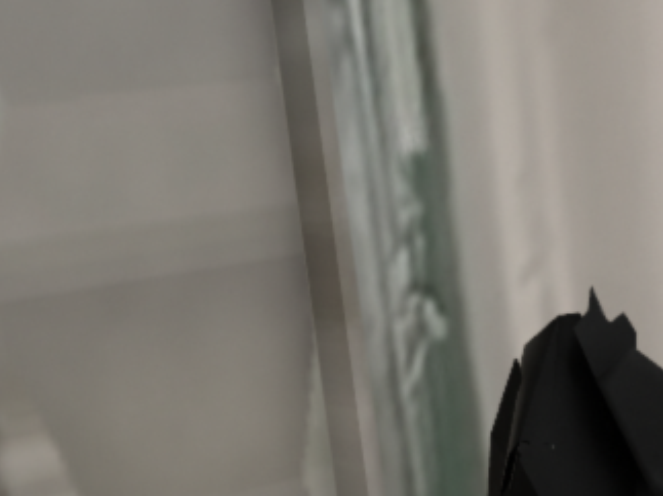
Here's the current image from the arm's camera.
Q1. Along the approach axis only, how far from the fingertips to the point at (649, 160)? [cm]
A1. 10.4

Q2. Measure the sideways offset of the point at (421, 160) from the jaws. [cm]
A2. 5.7 right

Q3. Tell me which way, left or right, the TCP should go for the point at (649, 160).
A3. right

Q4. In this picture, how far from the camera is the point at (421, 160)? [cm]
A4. 23.0

